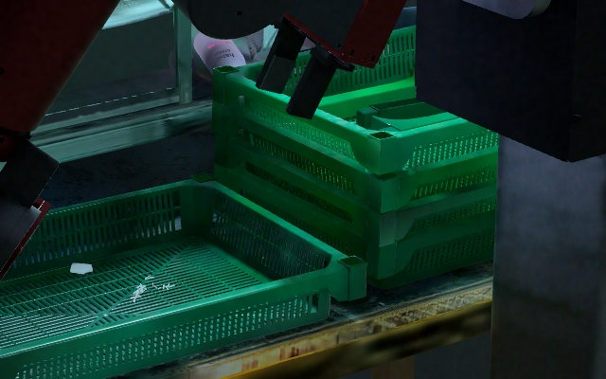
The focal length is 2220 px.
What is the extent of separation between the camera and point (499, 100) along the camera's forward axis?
1.676 m

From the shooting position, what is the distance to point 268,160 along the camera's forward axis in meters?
2.310

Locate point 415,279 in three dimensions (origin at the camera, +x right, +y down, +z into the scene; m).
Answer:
(0.113, 0.091, 2.248)

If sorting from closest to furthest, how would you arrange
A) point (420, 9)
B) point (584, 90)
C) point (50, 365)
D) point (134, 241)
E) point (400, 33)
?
point (584, 90) < point (420, 9) < point (50, 365) < point (134, 241) < point (400, 33)

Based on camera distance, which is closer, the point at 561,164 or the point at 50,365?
the point at 561,164

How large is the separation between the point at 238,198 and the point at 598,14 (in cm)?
76.6

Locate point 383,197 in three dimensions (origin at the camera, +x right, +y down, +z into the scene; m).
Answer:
(0.079, 0.008, 2.158)

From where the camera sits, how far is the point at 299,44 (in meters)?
2.155

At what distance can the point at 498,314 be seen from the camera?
184.1cm

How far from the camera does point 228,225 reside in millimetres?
2309

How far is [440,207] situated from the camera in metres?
2.209

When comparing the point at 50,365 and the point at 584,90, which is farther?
the point at 50,365

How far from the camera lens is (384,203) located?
7.091 ft

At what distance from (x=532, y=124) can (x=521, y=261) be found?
0.187 metres

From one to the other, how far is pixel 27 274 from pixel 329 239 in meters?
0.309

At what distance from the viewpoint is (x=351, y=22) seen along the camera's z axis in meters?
2.054

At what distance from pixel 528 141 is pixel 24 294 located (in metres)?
0.724
